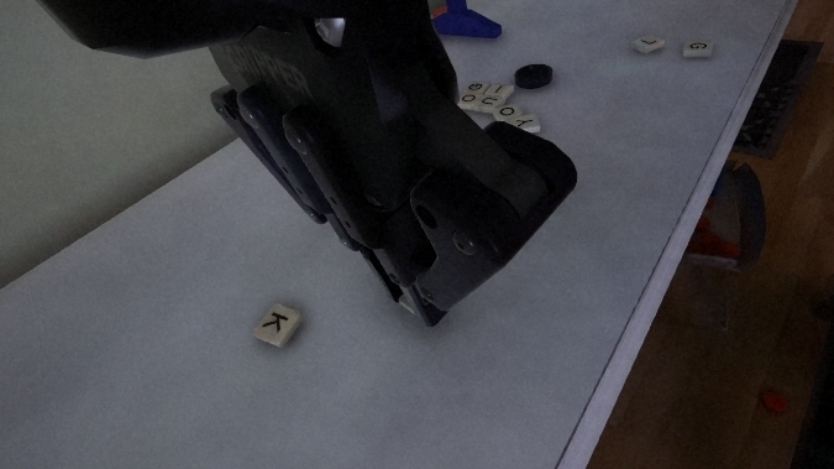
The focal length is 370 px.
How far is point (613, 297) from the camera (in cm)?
16.9
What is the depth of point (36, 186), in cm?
31.0
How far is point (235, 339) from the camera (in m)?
0.192
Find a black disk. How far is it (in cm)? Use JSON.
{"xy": [540, 78], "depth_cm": 29.9}
